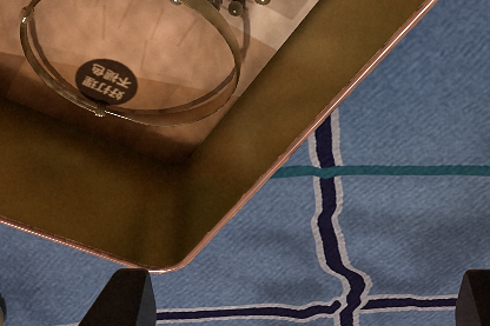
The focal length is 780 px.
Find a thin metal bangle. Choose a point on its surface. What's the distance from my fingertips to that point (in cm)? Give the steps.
Where the fingertips would meet: pixel (305, 290), depth: about 10.5 cm
Thin metal bangle: pixel (218, 19), depth: about 21.5 cm
Ahead = object depth - fingertip depth = 21.5 - 10.5 = 11.0 cm
Right of the fingertips: about -2.1 cm
Down from the fingertips: about -5.5 cm
Distance = sqrt(ahead^2 + right^2 + down^2) = sqrt(11.0^2 + (-2.1)^2 + (-5.5)^2) = 12.5 cm
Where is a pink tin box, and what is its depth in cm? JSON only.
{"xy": [93, 204], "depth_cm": 24.8}
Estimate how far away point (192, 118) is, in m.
0.251
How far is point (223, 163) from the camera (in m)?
0.246
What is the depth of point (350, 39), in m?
0.202
